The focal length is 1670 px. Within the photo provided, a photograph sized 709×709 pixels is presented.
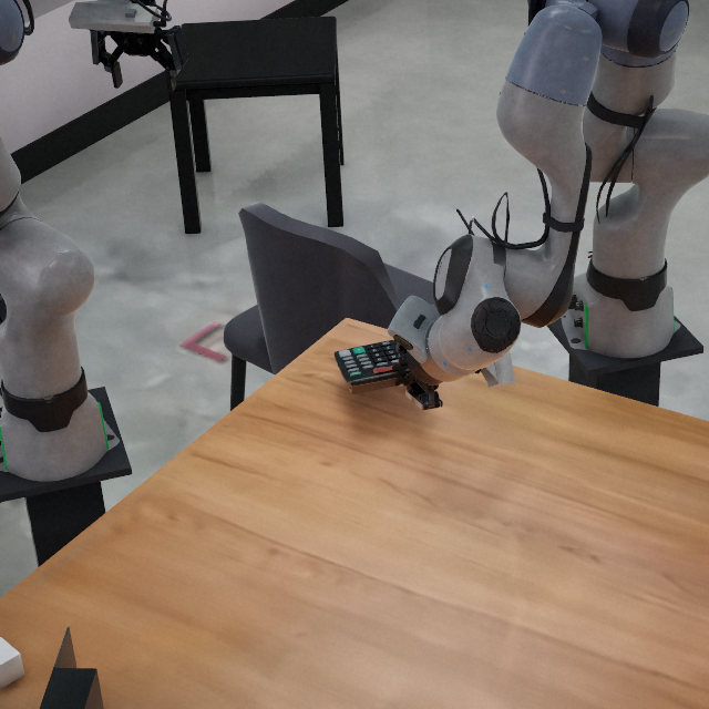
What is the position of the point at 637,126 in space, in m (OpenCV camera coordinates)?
(0.398, -0.320, 2.353)

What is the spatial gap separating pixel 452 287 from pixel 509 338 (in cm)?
10.4

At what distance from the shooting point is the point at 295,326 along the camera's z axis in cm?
301.4

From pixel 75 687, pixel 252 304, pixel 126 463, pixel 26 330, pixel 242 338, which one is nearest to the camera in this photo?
pixel 75 687

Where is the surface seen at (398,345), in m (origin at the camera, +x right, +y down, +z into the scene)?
(0.064, -0.014, 2.429)

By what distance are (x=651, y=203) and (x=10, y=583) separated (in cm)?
163.9

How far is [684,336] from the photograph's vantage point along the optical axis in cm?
262.1

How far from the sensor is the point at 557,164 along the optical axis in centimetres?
215.7

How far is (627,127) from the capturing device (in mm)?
2409

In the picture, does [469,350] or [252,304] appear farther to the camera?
[252,304]

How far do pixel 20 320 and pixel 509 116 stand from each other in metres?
0.699

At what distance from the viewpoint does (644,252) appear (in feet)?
8.190

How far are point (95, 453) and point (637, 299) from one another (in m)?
0.841

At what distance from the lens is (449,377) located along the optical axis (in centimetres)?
227.2

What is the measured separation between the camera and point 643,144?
2.408 m

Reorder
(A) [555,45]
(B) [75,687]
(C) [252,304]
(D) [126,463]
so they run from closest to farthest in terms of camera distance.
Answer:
(B) [75,687], (A) [555,45], (D) [126,463], (C) [252,304]

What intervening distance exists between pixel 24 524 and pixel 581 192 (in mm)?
1805

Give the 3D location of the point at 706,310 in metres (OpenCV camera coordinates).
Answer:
(0.881, -0.110, 4.192)

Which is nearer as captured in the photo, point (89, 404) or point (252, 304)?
point (89, 404)

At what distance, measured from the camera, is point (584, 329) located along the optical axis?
8.575 feet

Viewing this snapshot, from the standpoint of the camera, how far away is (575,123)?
2139 mm

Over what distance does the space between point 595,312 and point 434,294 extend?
0.424 m

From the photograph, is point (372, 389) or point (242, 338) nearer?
point (372, 389)
